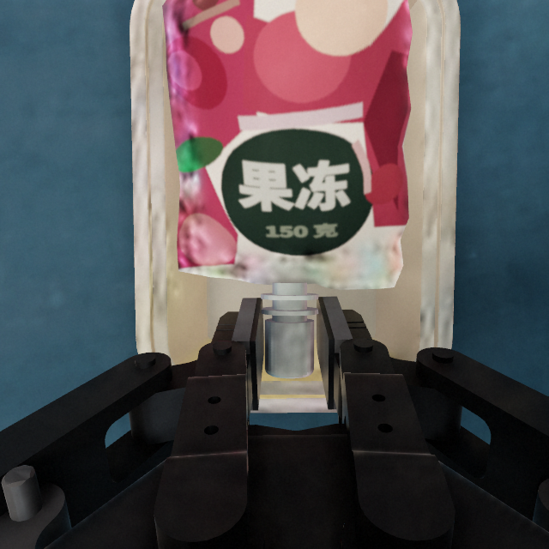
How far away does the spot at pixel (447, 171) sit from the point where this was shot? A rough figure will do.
7 inches.
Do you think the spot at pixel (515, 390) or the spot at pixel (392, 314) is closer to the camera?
The spot at pixel (515, 390).
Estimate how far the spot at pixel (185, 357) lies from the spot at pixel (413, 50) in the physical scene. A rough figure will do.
6 inches.
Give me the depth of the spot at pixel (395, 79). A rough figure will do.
6 inches.
